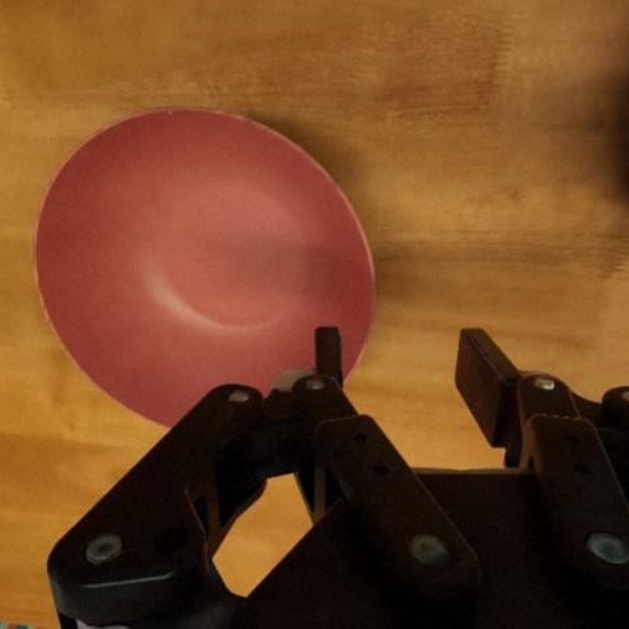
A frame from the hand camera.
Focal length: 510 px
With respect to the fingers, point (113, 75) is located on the left.
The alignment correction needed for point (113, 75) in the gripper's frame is 135 mm left and 95 mm up.
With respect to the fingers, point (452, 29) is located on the right.
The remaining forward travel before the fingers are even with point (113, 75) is 148 mm.
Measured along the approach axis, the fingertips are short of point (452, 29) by 124 mm.
